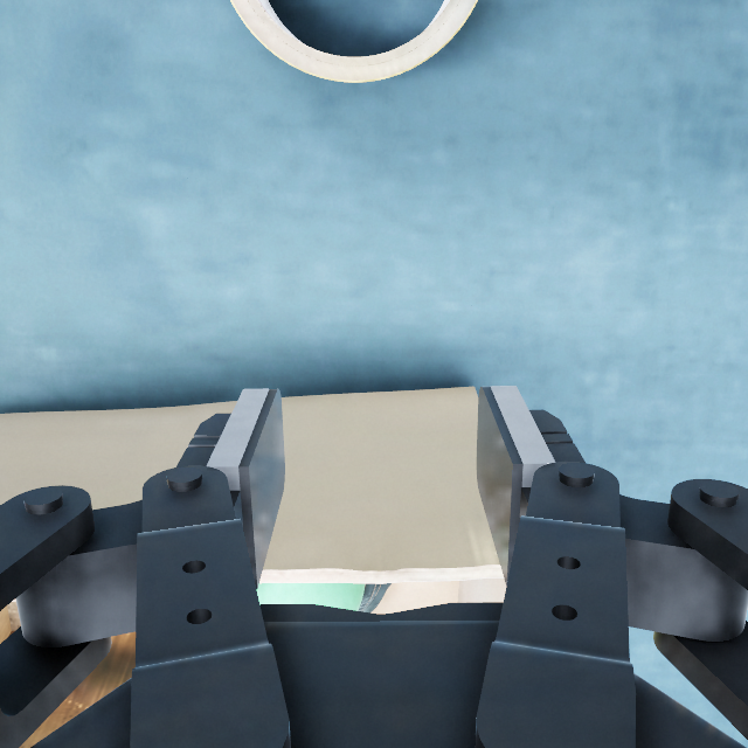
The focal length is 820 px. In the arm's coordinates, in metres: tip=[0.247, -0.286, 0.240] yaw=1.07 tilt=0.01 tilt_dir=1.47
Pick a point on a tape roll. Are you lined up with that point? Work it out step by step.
Tape roll: at (263, 14)
Where the gripper would land: (374, 246)
Gap right in the image ≈ -0.036 m
Gap up in the image ≈ 0.087 m
Image right, in the arm's axes = (cos(yaw), sin(yaw)) = (cos(1.07), sin(1.07)) = (0.480, 0.877)
Image up, in the arm's axes = (-sin(yaw), cos(yaw)) = (-0.877, 0.480)
Move = gap right × image right + gap up × image up = -0.036 × (0.480, 0.877) + 0.087 × (-0.877, 0.480) = (-0.094, 0.010) m
Goal = tip + move = (0.247, -0.286) + (-0.094, 0.010) = (0.153, -0.276) m
Length of the move = √((-0.094)² + 0.010²) = 0.095 m
Lined up (within 0.02 m)? 0.095 ≥ 0.02, so no
